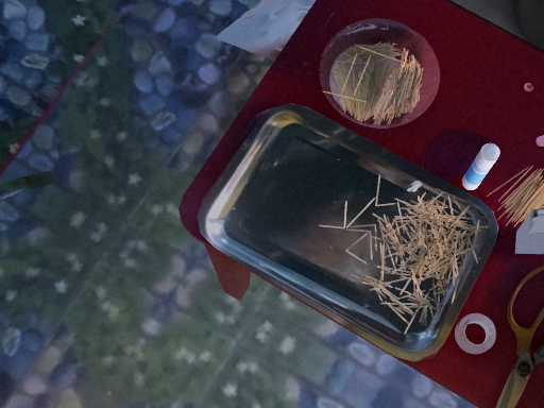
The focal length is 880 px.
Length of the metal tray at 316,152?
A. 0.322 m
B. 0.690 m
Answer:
A
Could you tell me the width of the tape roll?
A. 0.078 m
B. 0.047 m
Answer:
B
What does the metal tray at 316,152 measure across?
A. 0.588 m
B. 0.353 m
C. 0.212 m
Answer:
C
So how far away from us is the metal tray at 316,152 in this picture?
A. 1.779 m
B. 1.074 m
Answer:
B
